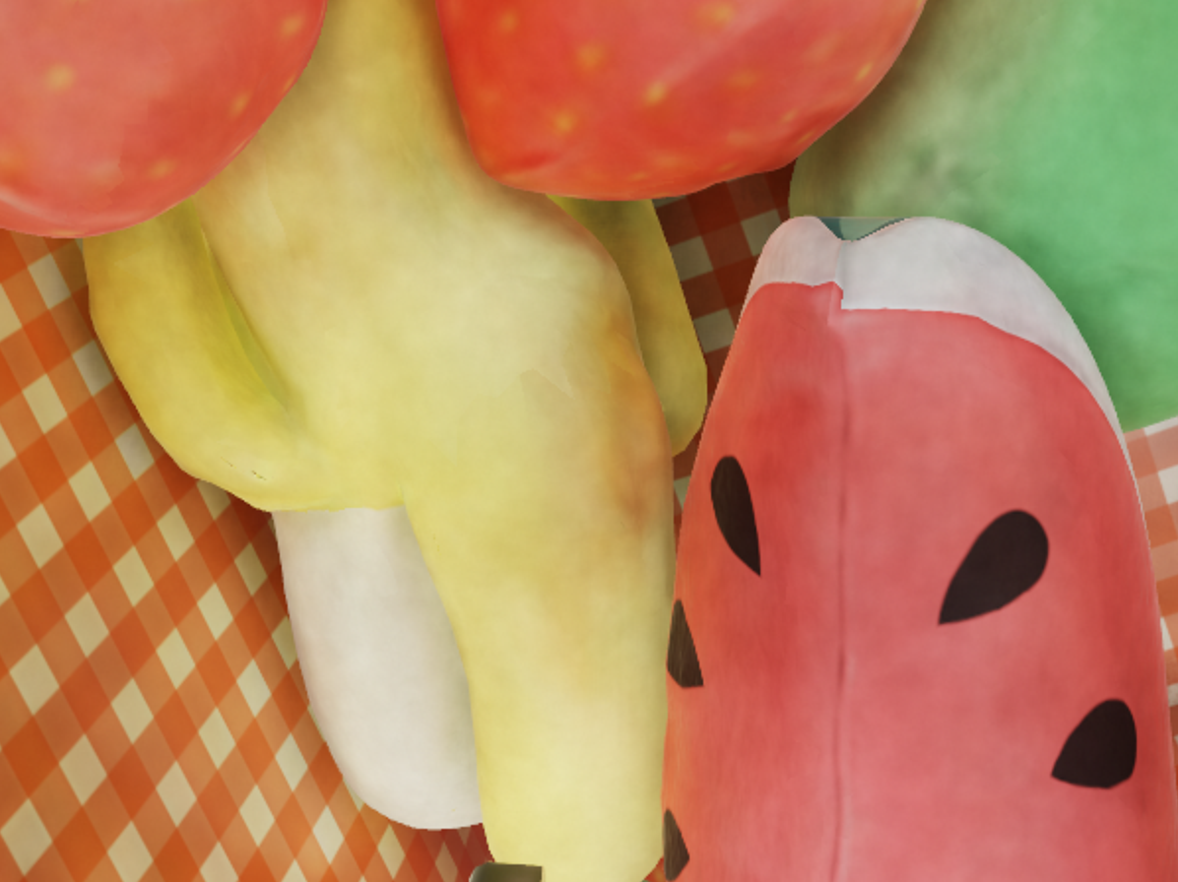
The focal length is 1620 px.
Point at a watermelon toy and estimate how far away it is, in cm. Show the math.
Pixel: (989, 709)
Opposite edges: (671, 617), (1159, 617)
Apparent size = 1159 - 671 = 488 px
True size ≈ 4.7 cm
Distance = focal length · true size / apparent size = 1620 · 4.7 / 488 = 15.6 cm
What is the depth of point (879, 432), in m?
0.14
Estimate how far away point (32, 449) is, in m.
0.17
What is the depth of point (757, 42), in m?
0.14
